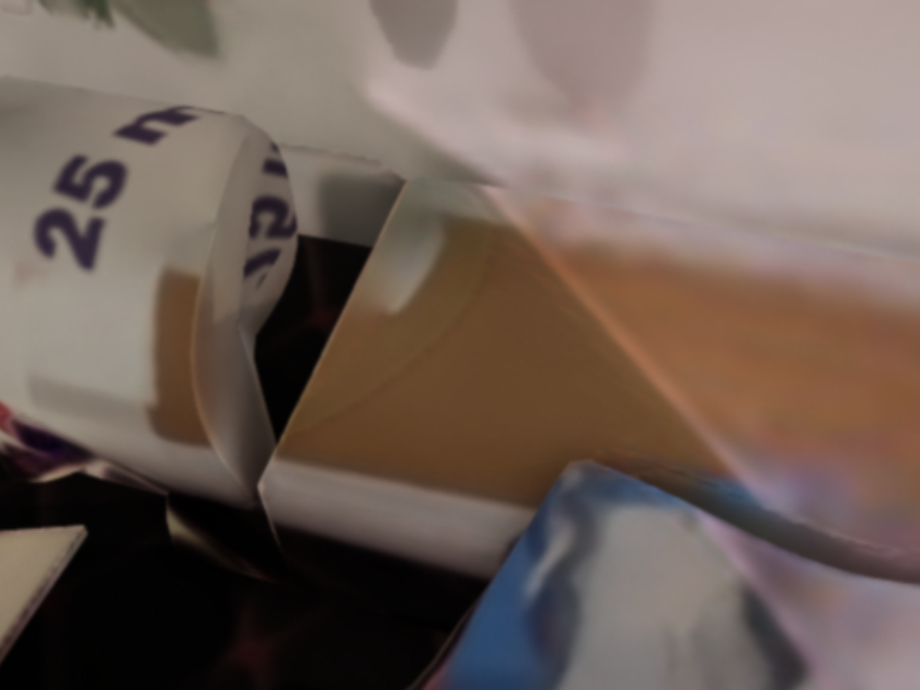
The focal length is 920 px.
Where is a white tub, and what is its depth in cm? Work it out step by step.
Position in the image: (36, 201)
Edge pixels: (58, 442), (118, 94)
Apparent size = sqrt((118 - 58)**2 + (442 - 94)**2) = 353 px
True size ~ 8.7 cm
Distance from the camera = focal length * true size / apparent size = 920 * 8.7 / 353 = 22.7 cm
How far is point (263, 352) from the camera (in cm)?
30.0
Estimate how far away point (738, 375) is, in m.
0.234
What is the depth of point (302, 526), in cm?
21.4
